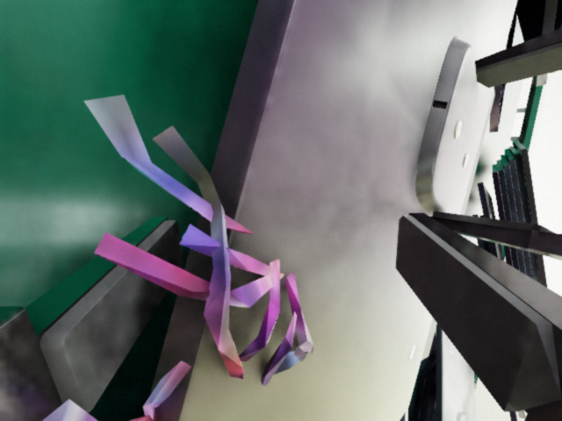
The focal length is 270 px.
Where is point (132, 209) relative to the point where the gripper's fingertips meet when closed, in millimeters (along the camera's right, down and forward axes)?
(-49, -9, 10)

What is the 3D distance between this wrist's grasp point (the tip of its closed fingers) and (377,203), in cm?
3.1

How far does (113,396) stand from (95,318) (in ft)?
0.246

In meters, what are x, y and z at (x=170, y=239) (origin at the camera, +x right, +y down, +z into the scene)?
(-0.028, 0.007, 0.070)

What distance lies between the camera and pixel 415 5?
7.7cm

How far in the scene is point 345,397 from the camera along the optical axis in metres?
0.099

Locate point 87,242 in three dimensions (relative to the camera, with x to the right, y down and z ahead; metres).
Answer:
(-0.056, 0.009, 0.080)

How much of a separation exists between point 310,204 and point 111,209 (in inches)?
2.48

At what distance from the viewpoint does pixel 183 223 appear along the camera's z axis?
0.101 metres

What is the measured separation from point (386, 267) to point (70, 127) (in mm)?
111

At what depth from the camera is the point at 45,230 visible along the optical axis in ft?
0.237

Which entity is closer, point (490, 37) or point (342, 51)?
point (342, 51)

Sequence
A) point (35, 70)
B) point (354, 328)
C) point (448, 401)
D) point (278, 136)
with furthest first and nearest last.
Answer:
point (448, 401) > point (354, 328) > point (35, 70) > point (278, 136)

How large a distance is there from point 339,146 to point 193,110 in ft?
0.198

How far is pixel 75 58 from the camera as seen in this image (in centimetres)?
7.1

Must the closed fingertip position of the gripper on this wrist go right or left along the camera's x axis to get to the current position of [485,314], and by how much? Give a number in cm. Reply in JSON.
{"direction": "right", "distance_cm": 3.1}

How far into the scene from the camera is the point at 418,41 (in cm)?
8.3

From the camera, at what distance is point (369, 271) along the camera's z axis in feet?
0.300

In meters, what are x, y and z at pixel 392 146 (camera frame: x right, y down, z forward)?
(0.035, -0.020, 0.085)

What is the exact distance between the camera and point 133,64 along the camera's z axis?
8.1 cm

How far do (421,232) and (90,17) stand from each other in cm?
10.0

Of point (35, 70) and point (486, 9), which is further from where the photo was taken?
point (486, 9)

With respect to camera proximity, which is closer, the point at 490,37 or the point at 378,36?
the point at 378,36

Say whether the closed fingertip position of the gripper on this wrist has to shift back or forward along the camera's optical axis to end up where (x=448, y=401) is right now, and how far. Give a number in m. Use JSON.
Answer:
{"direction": "forward", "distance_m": 0.365}

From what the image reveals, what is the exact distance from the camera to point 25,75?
0.065 meters

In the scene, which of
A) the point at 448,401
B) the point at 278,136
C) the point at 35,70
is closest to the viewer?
the point at 278,136

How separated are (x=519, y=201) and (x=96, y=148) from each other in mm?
669
